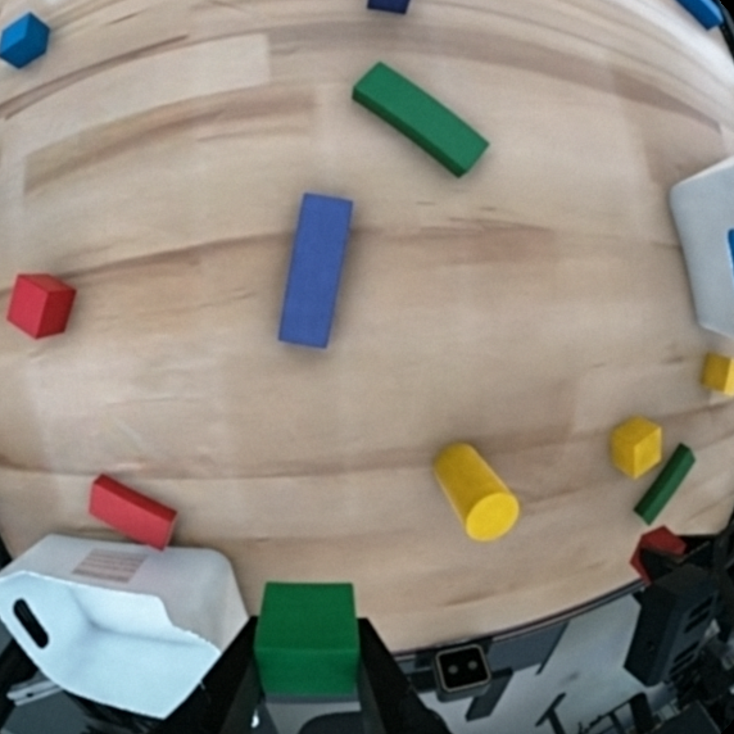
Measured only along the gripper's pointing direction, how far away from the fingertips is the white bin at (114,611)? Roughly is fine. Approximately 11 centimetres
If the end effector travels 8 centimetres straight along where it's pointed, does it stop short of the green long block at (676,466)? Yep
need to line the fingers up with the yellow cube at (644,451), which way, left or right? Right
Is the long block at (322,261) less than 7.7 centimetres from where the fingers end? Nope
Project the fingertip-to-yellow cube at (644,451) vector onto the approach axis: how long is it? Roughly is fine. Approximately 9 centimetres
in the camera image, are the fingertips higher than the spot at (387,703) Yep
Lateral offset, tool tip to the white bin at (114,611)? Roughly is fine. 18 centimetres left
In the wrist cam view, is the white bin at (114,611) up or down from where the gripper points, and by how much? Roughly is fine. 16 centimetres down
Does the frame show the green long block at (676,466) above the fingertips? Yep
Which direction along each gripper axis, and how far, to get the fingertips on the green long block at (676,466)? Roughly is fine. 31 centimetres right, 2 centimetres down, 10 centimetres forward
